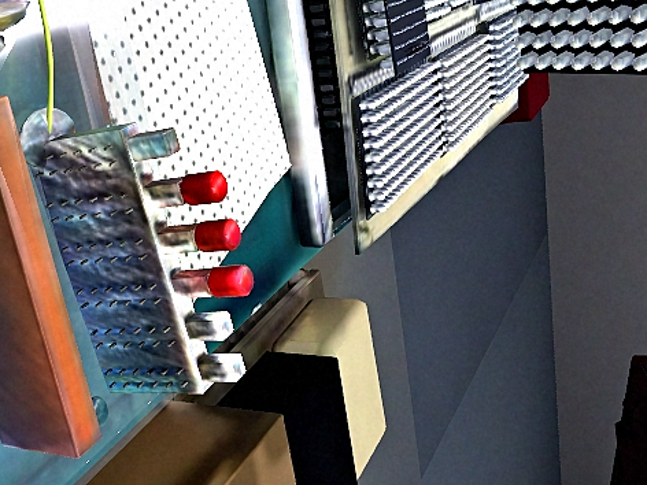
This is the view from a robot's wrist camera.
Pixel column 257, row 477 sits 128.6 centimetres from the camera.
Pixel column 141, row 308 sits 27.5 centimetres from the camera.
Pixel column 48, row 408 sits 24.1 centimetres from the camera.
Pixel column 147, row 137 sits 25.0 centimetres from the camera.
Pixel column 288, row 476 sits 138.0 centimetres from the camera.
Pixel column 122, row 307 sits 27.8 centimetres from the camera.
